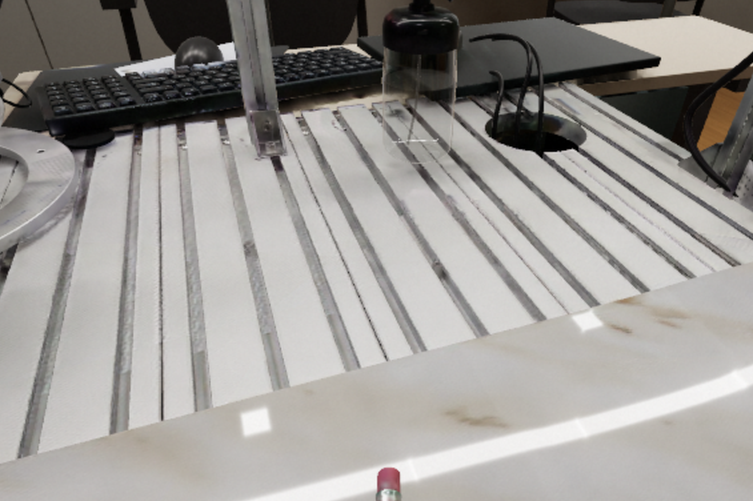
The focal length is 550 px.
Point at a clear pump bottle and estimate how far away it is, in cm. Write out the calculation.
Position in the image: (412, 79)
Opposite edges: (418, 163), (420, 54)
Apparent size = sqrt((420 - 418)^2 + (163 - 54)^2) = 109 px
Actual size ≈ 9.0 cm
Distance = focal length * actual size / apparent size = 550 * 9.0 / 109 = 45.4 cm
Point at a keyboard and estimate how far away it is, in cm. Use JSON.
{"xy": [157, 97], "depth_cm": 55.2}
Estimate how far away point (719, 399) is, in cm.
28.8
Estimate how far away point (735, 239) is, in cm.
40.9
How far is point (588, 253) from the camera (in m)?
0.391
